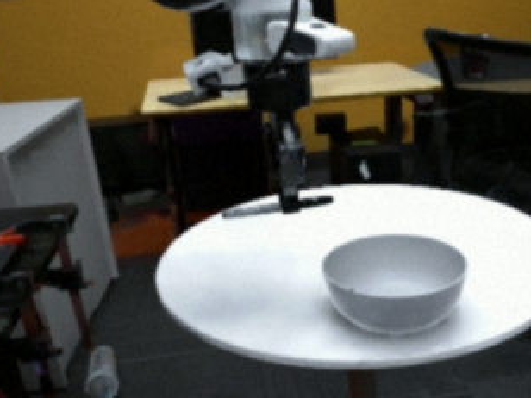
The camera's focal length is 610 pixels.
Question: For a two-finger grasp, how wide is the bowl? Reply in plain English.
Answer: My estimate is 0.15m.

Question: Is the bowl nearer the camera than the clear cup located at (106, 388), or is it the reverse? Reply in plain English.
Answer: The bowl is closer to the camera.

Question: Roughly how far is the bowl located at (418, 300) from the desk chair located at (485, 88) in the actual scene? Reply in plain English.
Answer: Somewhere around 1.46m.

